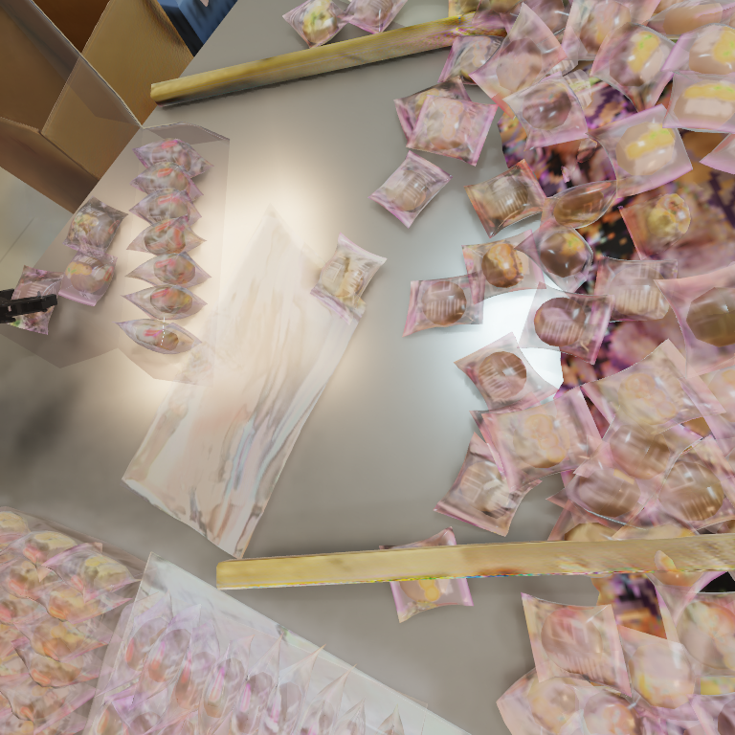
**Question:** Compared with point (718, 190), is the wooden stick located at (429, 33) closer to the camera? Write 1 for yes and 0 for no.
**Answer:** 0

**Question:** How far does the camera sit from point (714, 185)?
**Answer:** Maybe 475 mm.

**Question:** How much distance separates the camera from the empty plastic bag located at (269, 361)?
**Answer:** Roughly 607 mm.

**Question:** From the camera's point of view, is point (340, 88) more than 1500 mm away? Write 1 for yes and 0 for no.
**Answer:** 0

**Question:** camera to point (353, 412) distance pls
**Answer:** Roughly 583 mm from the viewpoint.

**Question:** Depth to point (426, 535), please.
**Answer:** Depth: 534 mm.

